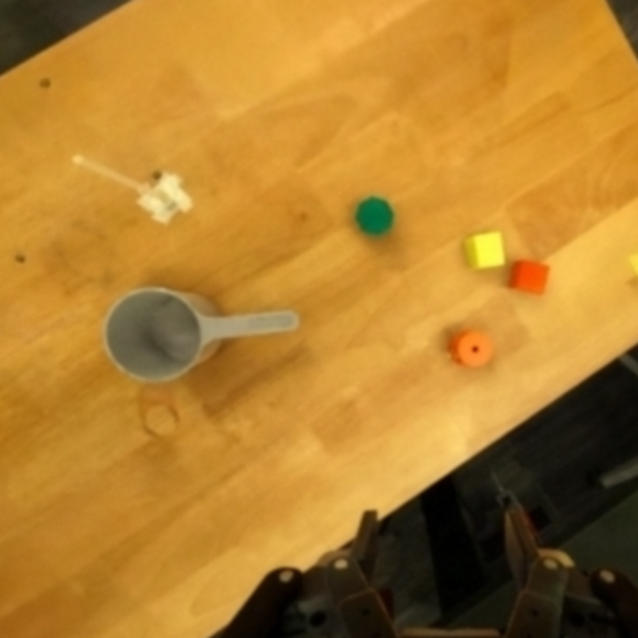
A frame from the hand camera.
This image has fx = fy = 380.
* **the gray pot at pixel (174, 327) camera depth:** 18.4 inches
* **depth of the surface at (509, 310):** 15.5 inches
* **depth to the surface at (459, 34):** 15.1 inches
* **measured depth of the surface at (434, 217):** 15.9 inches
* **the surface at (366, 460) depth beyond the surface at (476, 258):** 2.7 inches
